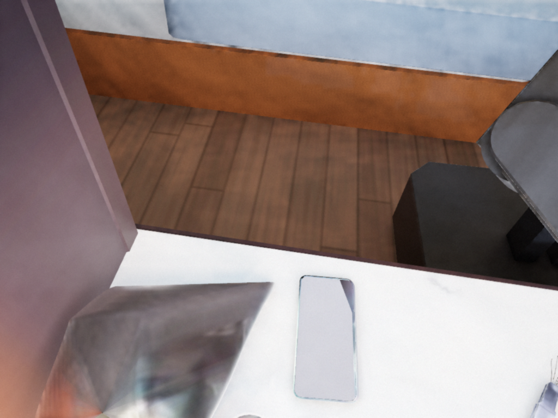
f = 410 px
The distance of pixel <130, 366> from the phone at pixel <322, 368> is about 232 millimetres.
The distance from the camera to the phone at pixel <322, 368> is 516 millimetres.
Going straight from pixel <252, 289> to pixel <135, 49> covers 1392 millimetres.
